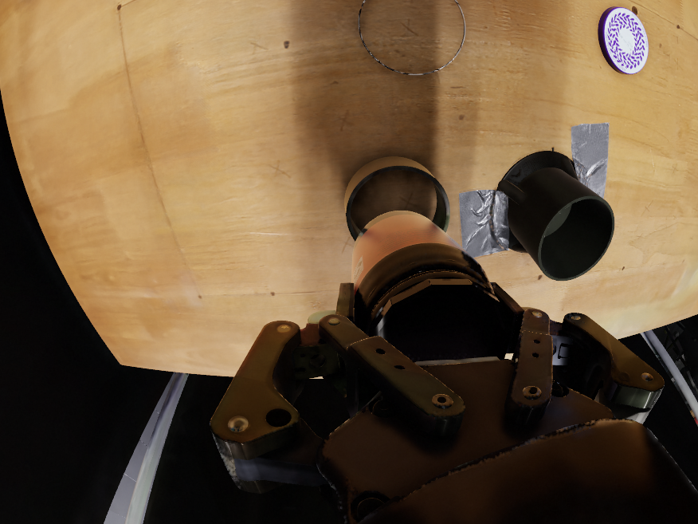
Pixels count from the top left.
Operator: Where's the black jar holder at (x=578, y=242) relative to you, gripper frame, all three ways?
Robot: 6.8 inches to the right, 0.4 inches up, 3.1 inches forward
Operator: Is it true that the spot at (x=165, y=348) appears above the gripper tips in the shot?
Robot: no
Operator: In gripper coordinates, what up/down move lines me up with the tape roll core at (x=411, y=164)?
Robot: 2.7 inches up
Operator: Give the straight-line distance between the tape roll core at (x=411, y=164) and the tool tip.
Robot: 4.1 inches
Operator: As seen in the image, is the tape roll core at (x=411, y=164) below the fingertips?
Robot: no
